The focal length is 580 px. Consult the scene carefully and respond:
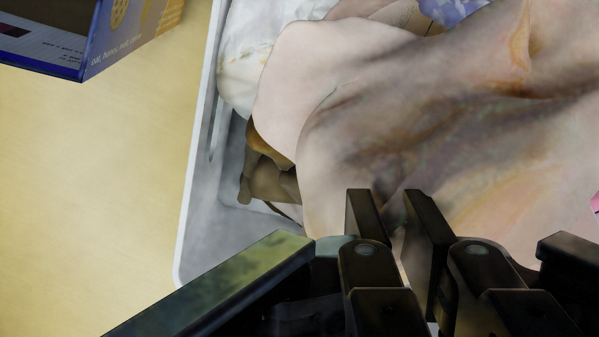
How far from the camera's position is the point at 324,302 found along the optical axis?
0.390ft

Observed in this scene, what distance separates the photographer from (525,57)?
8.54 inches

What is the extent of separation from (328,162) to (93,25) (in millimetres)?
158

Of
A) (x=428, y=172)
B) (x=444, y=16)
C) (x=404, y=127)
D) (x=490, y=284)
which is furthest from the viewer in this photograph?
(x=444, y=16)

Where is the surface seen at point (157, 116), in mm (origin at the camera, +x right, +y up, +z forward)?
(-136, 50, 553)

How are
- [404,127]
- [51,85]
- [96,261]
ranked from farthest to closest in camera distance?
[96,261]
[51,85]
[404,127]

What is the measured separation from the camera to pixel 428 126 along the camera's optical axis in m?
0.210

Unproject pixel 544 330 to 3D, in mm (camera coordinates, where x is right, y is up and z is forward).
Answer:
(39, -26, 92)

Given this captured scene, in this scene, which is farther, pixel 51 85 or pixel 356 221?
pixel 51 85

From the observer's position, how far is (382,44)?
0.841 ft

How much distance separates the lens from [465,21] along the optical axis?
0.230 m

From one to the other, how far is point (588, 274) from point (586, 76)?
116 millimetres

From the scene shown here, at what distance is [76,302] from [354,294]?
1.933 feet

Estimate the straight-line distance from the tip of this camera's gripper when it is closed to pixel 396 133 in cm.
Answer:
5.7

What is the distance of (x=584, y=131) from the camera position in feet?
0.592

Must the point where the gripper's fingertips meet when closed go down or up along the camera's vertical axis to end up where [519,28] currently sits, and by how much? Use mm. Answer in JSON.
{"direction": "up", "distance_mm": 67}

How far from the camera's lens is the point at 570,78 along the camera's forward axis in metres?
0.212

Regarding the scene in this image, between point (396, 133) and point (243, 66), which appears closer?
point (396, 133)

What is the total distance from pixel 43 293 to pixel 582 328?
602 mm

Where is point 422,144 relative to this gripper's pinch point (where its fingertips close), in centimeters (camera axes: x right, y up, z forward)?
(1.6, 2.3, 2.3)

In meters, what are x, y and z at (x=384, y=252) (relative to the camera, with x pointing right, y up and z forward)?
(0.018, -0.018, 0.124)

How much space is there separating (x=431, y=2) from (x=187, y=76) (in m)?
0.272

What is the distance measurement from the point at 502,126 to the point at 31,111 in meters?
0.494

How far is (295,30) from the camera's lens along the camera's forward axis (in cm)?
26.8

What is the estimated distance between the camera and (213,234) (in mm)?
519

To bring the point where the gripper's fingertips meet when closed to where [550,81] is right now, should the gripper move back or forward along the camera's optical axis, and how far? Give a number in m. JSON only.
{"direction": "forward", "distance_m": 0.045}

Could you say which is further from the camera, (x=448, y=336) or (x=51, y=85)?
(x=51, y=85)
